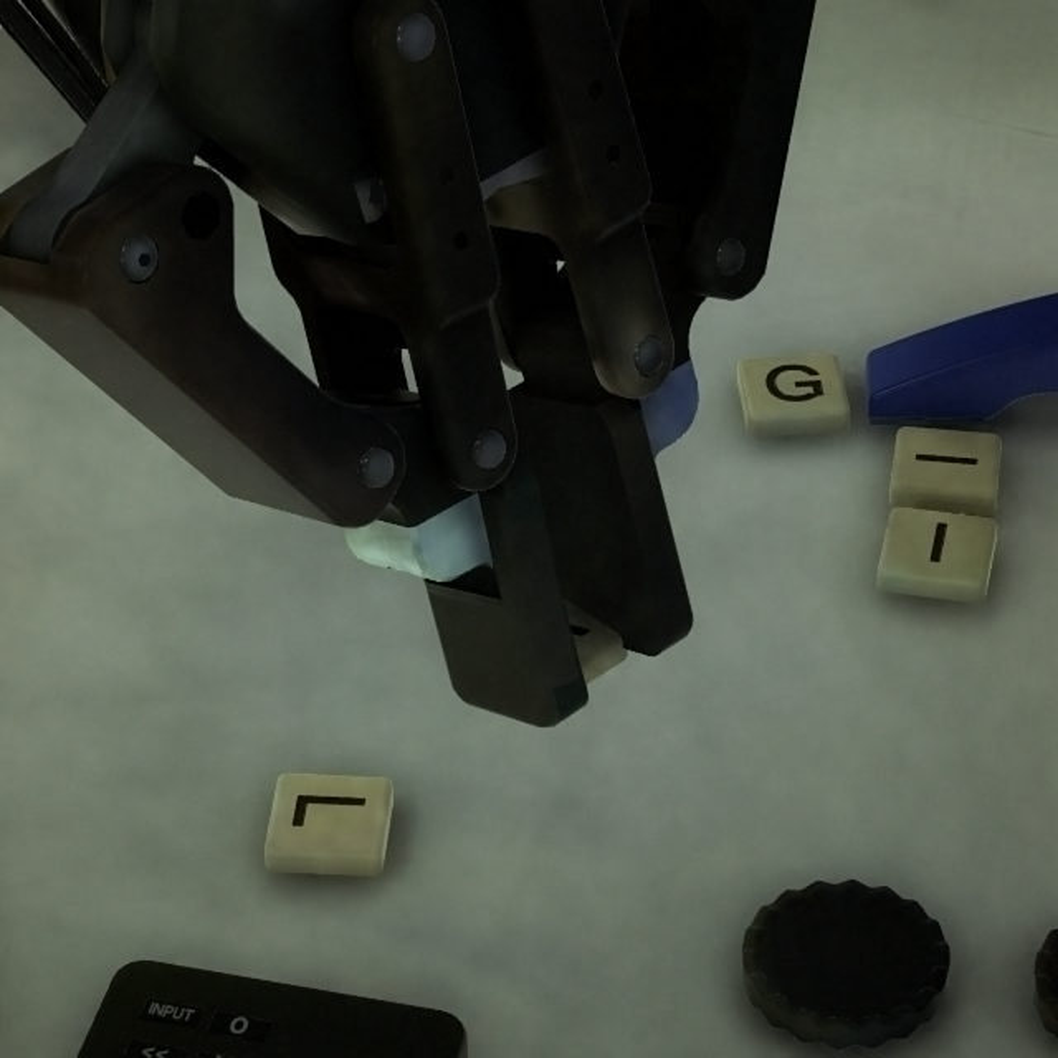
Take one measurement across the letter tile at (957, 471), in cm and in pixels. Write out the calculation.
True size ≈ 1.9 cm
Edges: (892, 466), (998, 475)
Size in the image = √((998 - 892)² + (475 - 466)²) = 106 px
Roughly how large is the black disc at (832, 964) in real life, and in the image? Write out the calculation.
True size ≈ 3.2 cm
Edges: (742, 964), (950, 964)
Size in the image = 950 - 742 = 208 px
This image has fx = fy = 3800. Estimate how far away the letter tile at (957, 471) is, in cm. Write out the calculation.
Depth = focal length · true size / size in the image = 3800 · 1.9 / 106 = 68.1 cm
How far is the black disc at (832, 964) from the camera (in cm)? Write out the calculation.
Depth = focal length · true size / size in the image = 3800 · 3.2 / 208 = 58.5 cm
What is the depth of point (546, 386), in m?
0.522
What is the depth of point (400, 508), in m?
0.494
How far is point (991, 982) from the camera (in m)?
0.597
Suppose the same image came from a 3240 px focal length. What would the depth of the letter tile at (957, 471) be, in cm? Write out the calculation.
Depth = focal length · true size / size in the image = 3240 · 1.9 / 106 = 58.1 cm
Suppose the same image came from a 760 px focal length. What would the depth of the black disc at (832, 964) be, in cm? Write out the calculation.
Depth = focal length · true size / size in the image = 760 · 3.2 / 208 = 11.7 cm
